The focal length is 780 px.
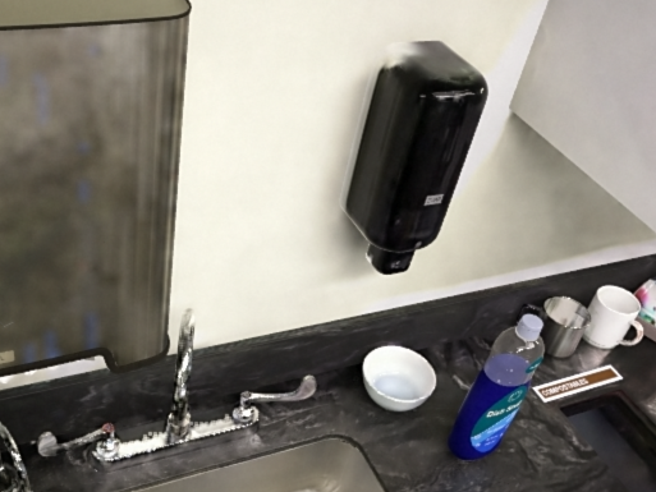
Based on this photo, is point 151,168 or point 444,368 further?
point 444,368

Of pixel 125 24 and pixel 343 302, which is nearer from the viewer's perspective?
pixel 125 24

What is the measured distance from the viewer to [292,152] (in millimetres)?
971

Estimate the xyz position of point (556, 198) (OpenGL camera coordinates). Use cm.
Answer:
(36.7, 7.5, -128.3)

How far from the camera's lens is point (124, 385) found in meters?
1.071

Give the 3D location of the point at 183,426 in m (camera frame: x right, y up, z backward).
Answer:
(-0.164, -0.205, -0.867)

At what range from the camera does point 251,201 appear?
0.990 m

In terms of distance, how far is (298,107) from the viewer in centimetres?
93.3

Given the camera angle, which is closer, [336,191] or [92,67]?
[92,67]

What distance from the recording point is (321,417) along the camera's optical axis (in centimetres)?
119.4

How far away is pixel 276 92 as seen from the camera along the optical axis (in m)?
0.905

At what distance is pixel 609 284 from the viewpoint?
150.5 cm

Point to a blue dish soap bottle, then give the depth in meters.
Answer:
[515,344], 1.048 meters

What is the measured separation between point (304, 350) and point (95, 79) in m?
0.715

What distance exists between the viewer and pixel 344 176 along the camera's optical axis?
3.402 feet

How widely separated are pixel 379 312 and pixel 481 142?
0.316 m

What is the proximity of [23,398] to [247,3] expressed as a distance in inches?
22.83

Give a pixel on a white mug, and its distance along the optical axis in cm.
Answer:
(608, 320), 140.2 cm

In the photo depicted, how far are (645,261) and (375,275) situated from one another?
616 mm
